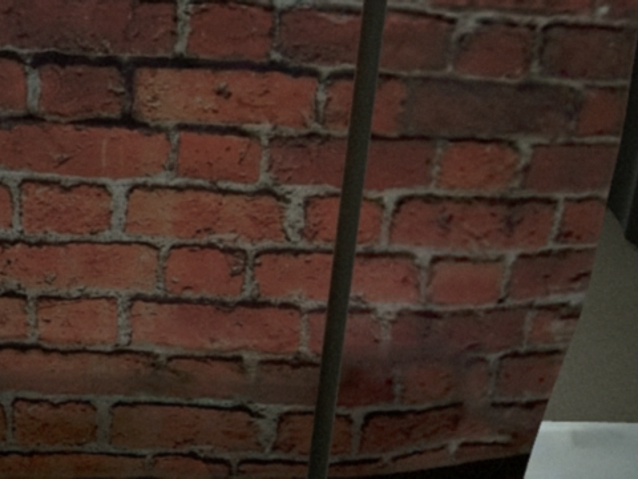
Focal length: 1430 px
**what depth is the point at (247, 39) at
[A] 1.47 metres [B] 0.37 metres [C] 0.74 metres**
A

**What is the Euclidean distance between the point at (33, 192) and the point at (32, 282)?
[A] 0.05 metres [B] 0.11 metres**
B

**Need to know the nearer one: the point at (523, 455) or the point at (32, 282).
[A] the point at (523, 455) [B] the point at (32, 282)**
B

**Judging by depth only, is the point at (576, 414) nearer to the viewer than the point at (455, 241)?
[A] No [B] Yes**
A

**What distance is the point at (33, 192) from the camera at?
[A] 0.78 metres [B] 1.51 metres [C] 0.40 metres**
B

